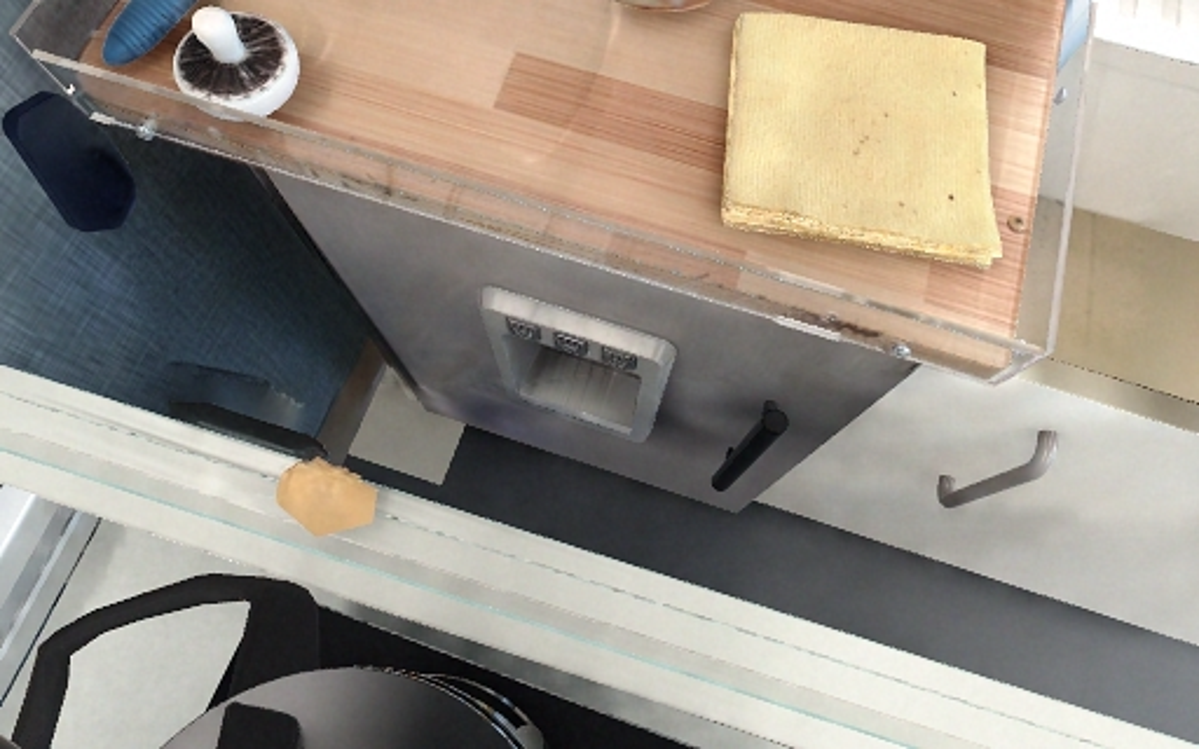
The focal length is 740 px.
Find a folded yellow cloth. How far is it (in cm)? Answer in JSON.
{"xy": [858, 108], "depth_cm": 30.1}
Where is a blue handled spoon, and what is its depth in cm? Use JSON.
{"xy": [155, 24], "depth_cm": 30.0}
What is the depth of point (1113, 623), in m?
0.739
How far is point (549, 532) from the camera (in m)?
0.758
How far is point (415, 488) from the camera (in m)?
0.770
